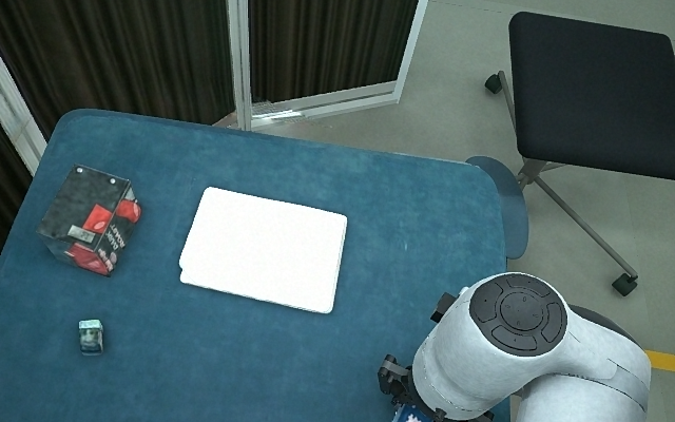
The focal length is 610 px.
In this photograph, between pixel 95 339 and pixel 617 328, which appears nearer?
pixel 617 328

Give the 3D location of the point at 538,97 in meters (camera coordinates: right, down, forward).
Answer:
(0.457, -0.258, 1.396)

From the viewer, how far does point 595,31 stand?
153.4cm

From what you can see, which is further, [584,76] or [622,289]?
[622,289]

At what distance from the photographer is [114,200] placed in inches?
32.38

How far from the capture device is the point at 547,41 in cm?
149.3

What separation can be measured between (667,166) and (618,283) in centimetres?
45.7

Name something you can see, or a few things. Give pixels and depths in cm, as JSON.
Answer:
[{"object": "white rectangular slab", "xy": [228, 257], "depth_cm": 86.7}, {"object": "office chair", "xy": [560, 83], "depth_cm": 142.6}]

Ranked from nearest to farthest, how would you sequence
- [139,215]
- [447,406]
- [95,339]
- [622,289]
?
[447,406] → [95,339] → [139,215] → [622,289]

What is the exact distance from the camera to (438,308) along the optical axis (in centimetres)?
64.8

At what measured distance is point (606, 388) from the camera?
1.547 feet

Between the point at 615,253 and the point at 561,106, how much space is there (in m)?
0.521

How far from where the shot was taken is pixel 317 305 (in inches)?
33.35

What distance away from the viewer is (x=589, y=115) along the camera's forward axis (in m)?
1.387

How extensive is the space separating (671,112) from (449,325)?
46.93 inches

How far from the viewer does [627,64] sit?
148.6 cm

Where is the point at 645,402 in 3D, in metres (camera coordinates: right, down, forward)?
(0.245, 0.152, 0.488)

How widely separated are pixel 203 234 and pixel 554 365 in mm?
551
